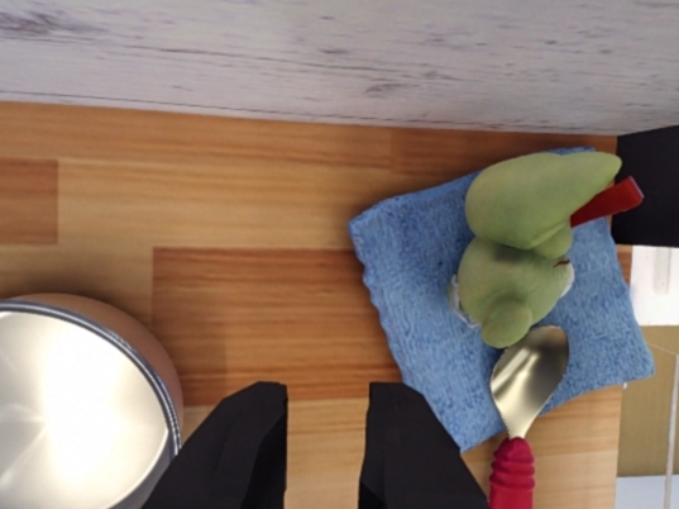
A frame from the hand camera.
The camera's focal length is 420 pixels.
the green plush toy from gripper fingertips - 7.5 cm
tool-frame up/down offset to the spot at pixel [135, 436] - down: 4.4 cm
Cam view up-or-down from the gripper's centerline for the spot at pixel [229, 246] - up
claw tip to the spoon distance - 10.8 cm
